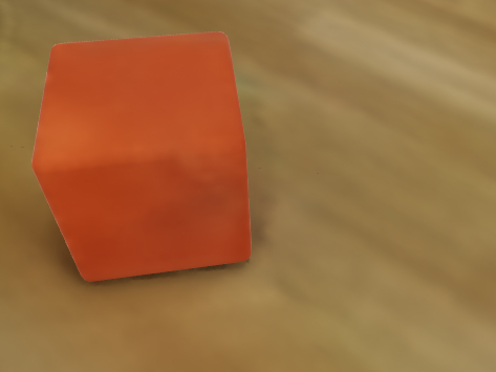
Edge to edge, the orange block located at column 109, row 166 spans 5 centimetres.
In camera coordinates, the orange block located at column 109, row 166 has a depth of 14 centimetres.
